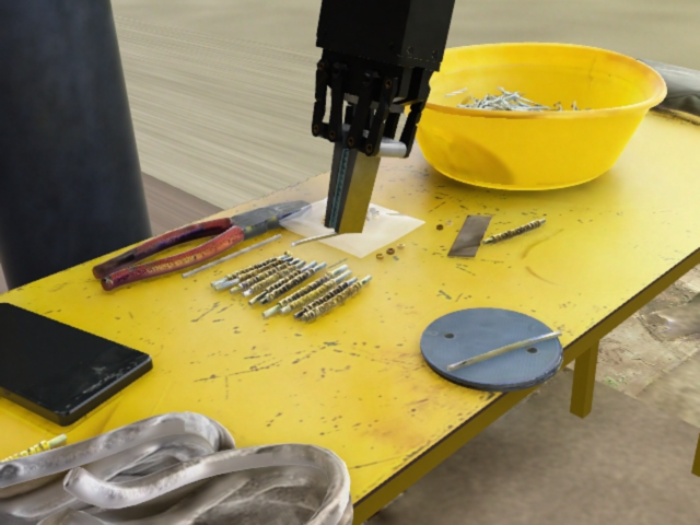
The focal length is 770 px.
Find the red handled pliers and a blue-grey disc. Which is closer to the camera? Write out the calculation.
Red handled pliers: pixel (113, 279), depth ≈ 57.6 cm
Blue-grey disc: pixel (497, 325), depth ≈ 50.3 cm
Depths: 50.3 < 57.6
Closer to the camera: blue-grey disc
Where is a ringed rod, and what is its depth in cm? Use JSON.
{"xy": [265, 283], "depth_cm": 56.9}
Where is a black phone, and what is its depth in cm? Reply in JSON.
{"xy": [86, 368], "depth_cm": 47.6}
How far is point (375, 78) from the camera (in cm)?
52.0
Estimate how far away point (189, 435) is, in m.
0.422
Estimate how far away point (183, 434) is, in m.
0.423
